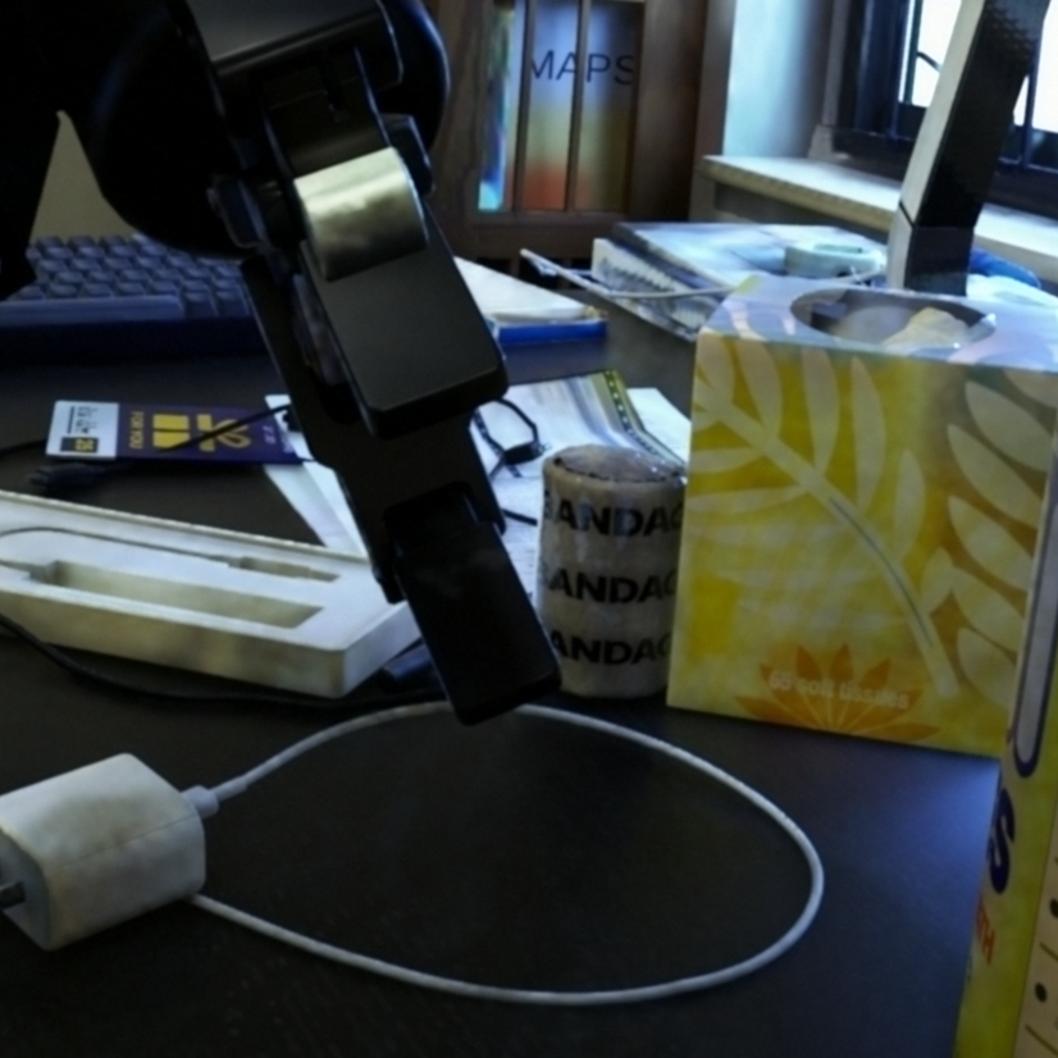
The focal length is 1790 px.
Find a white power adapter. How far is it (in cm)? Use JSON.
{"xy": [122, 829], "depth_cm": 43.7}
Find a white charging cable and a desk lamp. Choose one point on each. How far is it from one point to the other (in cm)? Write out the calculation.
White charging cable: at (424, 980), depth ≈ 43.0 cm
Desk lamp: at (926, 210), depth ≈ 90.3 cm
Gap across the image ≈ 34.6 cm
Depth gap = 90.3 - 43.0 = 47.3 cm
Total distance = √(gap across the image² + depth gap²) = √(34.6² + 47.3²) = 58.6 cm
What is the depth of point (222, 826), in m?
0.50
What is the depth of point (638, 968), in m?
0.45
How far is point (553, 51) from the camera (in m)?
1.84
